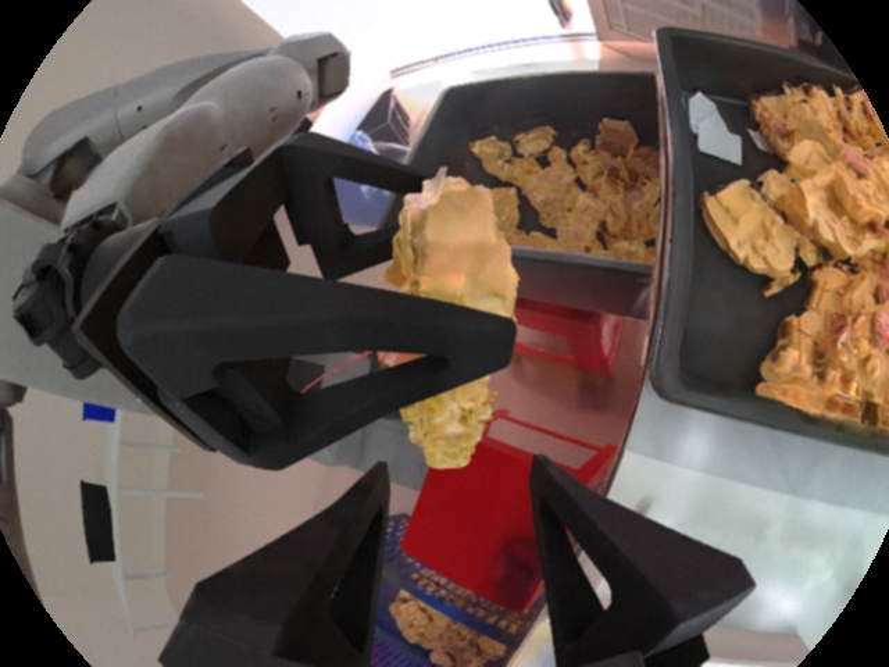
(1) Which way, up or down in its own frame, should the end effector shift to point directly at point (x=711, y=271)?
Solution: up
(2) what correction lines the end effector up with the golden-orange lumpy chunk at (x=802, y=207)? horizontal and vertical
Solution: right by 11.1 inches / up by 4.9 inches
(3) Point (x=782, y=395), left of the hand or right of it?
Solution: right
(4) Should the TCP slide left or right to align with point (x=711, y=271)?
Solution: right
